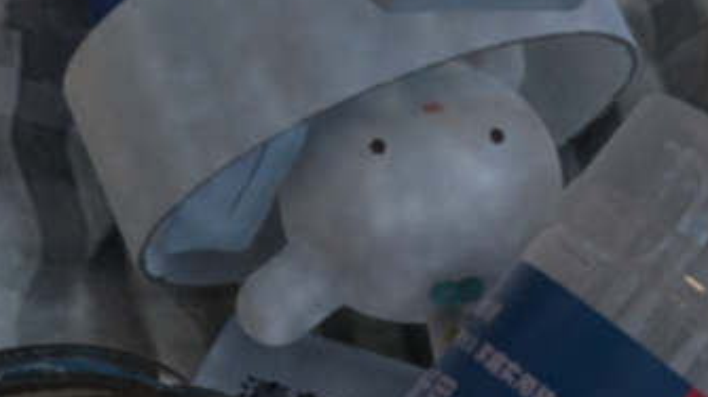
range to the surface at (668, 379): 17.9 inches.
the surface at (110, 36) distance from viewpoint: 19.7 inches.
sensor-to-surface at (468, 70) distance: 20.3 inches.
